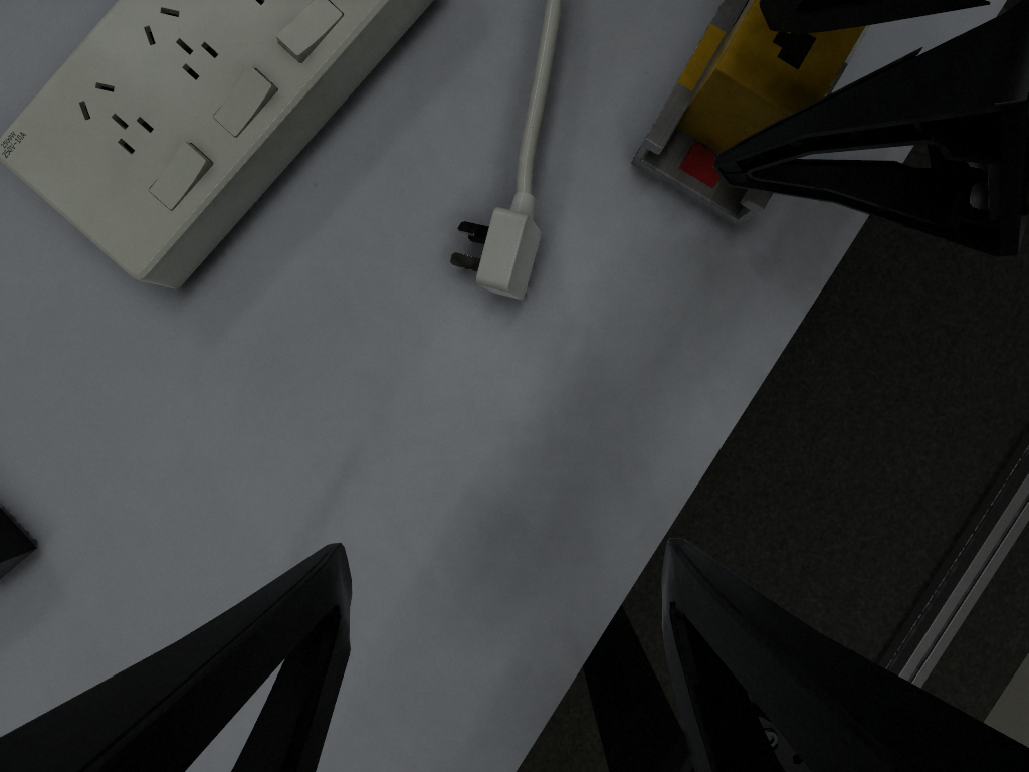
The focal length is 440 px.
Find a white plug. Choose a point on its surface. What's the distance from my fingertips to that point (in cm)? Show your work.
Where the fingertips would meet: at (502, 568), depth ≈ 9.4 cm
White plug: at (516, 243), depth ≈ 19.2 cm
Ahead = object depth − fingertip depth = 19.2 − 9.4 = 9.8 cm
Right of the fingertips ≈ 0.3 cm
Down from the fingertips ≈ -10.1 cm
Distance = √(ahead² + right² + down²) = √(9.8² + 0.3² + (-10.1)²) = 14.1 cm
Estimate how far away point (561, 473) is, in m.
0.237
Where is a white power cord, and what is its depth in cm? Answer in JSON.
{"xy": [532, 123], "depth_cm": 20.4}
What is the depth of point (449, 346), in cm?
23.3
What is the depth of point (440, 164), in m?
0.228
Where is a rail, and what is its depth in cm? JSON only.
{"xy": [700, 183], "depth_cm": 22.1}
